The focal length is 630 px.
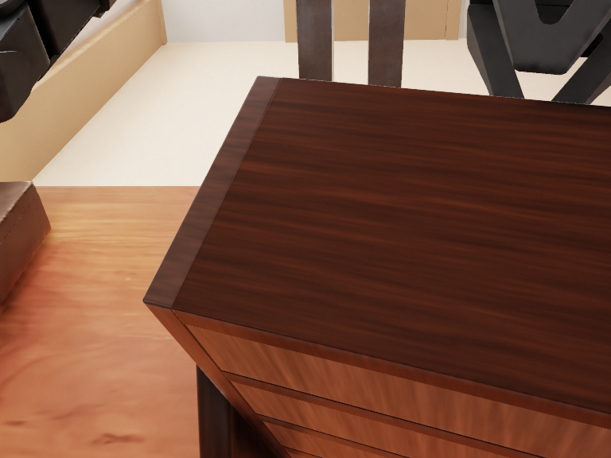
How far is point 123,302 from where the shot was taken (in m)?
0.417

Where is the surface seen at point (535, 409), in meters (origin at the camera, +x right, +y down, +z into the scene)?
(0.046, 0.036, 0.124)

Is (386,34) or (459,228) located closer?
(459,228)

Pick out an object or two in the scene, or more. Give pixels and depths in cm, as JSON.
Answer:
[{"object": "flat brown box", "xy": [23, 233], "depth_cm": 45.5}]

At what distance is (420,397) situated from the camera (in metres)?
0.142

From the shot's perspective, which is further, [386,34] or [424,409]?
[386,34]

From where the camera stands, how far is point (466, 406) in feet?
0.448

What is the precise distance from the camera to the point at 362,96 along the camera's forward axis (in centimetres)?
17.2

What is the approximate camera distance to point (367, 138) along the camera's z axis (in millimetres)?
163

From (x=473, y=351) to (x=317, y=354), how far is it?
3.4 cm

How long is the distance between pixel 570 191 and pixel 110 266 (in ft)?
1.221

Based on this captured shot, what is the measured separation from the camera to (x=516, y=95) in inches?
8.68

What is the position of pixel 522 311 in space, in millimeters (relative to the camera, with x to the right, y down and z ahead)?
(44, 17, 129)

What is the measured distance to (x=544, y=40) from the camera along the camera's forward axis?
18.3 cm

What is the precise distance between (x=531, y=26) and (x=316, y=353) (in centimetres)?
11.9

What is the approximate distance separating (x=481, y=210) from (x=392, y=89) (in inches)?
1.84

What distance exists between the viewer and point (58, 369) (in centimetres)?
36.6

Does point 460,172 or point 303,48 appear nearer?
point 460,172
